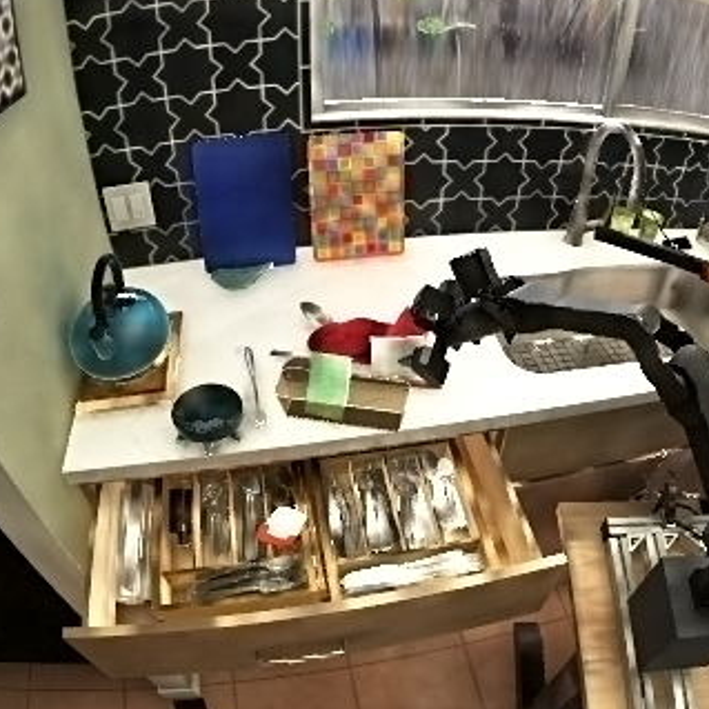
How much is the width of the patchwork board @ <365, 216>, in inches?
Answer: 9.0
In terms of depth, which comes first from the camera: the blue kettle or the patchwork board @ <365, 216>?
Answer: blue kettle
